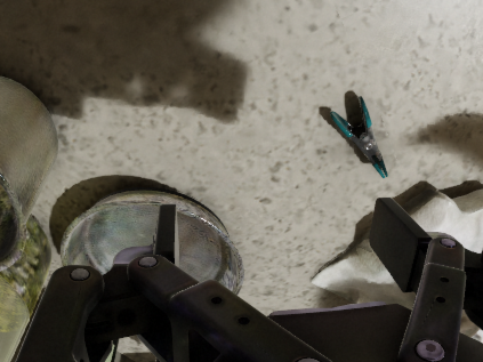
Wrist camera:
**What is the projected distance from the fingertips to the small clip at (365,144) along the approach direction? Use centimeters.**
7.1

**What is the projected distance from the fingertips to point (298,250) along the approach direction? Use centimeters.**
11.7

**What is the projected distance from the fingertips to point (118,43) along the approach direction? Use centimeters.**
8.7

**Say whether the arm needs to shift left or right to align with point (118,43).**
left

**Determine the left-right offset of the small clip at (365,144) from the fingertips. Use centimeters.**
6.8 to the right

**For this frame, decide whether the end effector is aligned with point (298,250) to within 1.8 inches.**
no

